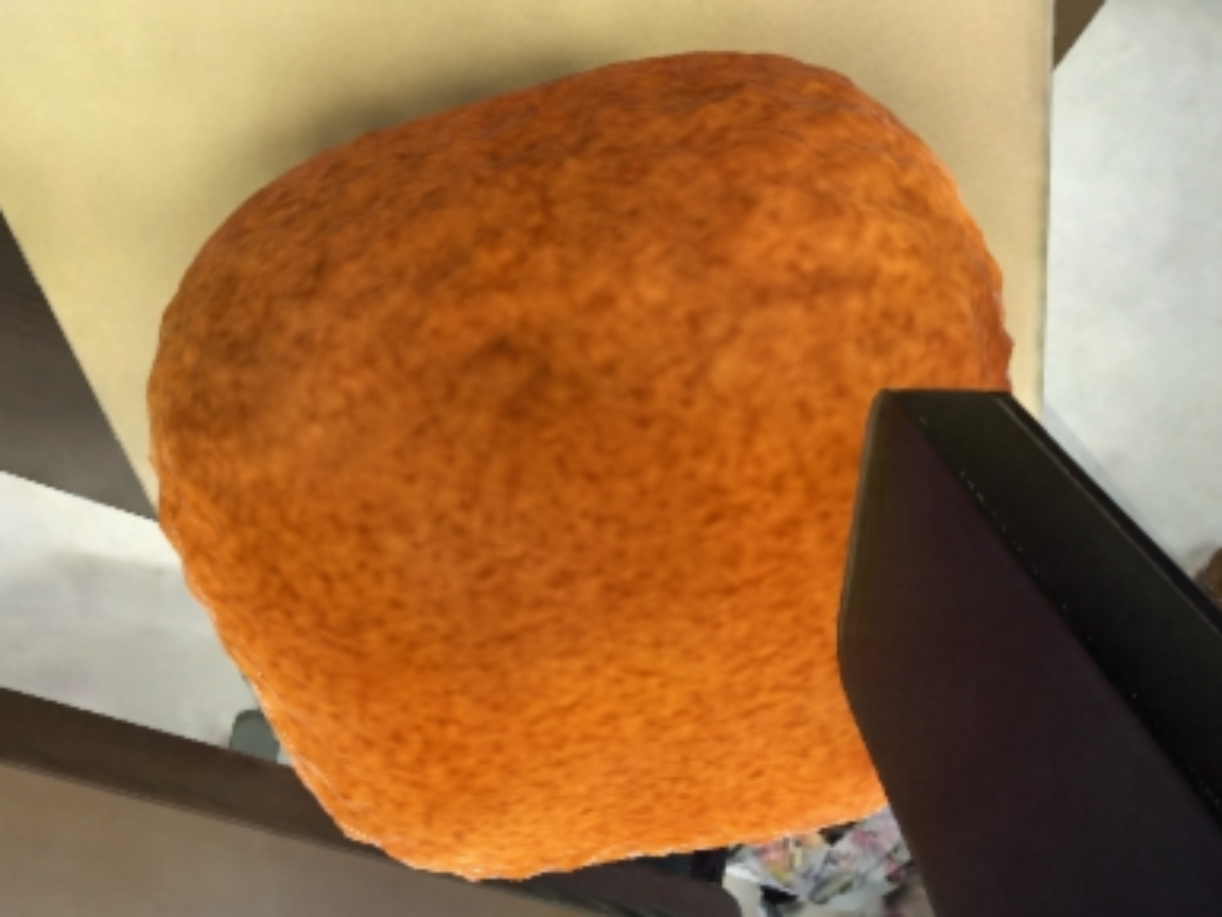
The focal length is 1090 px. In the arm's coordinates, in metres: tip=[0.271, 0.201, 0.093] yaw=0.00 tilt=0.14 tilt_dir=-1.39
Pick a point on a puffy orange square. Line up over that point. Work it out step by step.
Puffy orange square: pixel (459, 421)
Going straight down, the gripper lands at: (418, 255)
Offset right in the picture: about 0.004 m
Offset up in the picture: about -0.012 m
Picture right, in the arm's axes = (cos(yaw), sin(yaw)) = (cos(0.00), sin(0.00)) = (1.000, 0.000)
Picture up, in the arm's axes = (-sin(yaw), cos(yaw)) = (0.000, 1.000)
Move = offset right * picture right + offset up * picture up = 0.004 * (1.000, 0.000) + (-0.012) * (0.000, 1.000) = (0.004, -0.012) m
Goal = tip + move = (0.271, 0.201) + (0.004, -0.012) = (0.275, 0.189) m
Distance to move = sqrt(0.004^2 + (-0.012)^2) = 0.013 m
Already lined up (within 0.02 m)? 0.013 < 0.02, so yes
